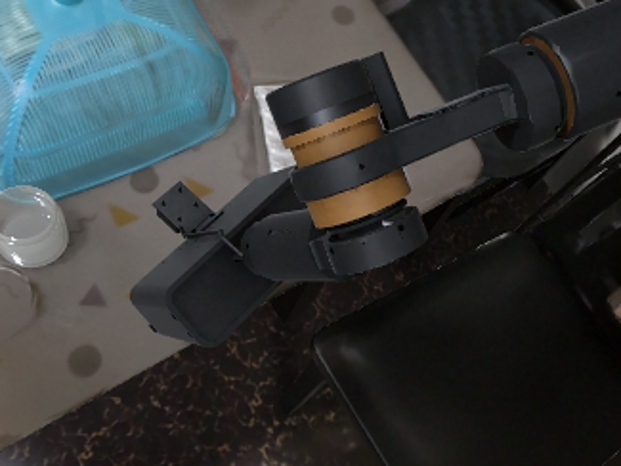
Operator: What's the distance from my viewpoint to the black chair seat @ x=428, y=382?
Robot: That's 1136mm.
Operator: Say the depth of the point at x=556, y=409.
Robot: Somewhere near 1155mm.
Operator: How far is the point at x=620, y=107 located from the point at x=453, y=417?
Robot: Estimated: 818mm.
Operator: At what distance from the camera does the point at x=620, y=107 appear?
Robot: It's roughly 379mm from the lens.
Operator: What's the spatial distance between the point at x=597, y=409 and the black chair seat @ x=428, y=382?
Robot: 276mm
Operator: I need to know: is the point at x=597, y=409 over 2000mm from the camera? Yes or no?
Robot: No
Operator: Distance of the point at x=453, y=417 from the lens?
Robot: The camera is 1123mm from the point at x=453, y=417.
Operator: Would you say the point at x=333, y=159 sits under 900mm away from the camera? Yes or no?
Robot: Yes
